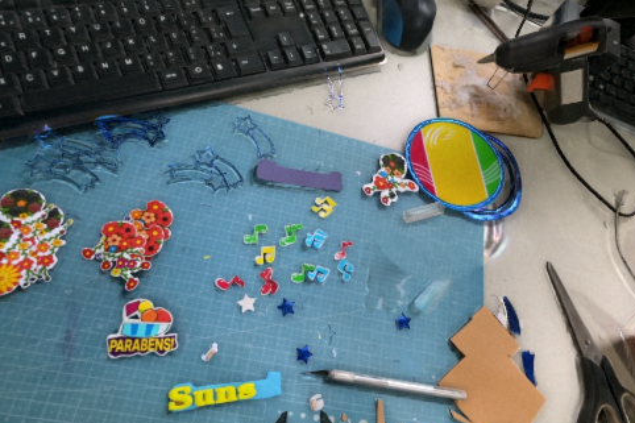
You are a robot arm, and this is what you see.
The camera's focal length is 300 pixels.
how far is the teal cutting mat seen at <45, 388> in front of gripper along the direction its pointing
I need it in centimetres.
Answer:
Approx. 6.1 cm.
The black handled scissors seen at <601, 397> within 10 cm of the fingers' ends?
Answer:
No.
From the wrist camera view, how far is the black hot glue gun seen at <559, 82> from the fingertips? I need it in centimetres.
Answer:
Approx. 42.1 cm.
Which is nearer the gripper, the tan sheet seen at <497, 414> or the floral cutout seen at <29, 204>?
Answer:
The tan sheet.
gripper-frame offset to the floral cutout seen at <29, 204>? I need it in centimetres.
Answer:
Left by 21.6 cm, up by 11.0 cm and forward by 9.4 cm.
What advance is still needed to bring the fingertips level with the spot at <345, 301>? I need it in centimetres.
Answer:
Approx. 12.0 cm.
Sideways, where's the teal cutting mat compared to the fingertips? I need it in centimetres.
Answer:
Left by 18.2 cm.
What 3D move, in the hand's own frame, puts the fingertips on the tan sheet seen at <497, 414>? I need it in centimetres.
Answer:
Right by 16.7 cm, down by 6.9 cm and forward by 10.8 cm.
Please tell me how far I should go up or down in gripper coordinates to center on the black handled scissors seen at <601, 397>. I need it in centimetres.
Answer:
Down by 6.4 cm.
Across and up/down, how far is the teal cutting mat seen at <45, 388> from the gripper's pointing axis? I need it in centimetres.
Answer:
Left by 18.2 cm and down by 2.0 cm.
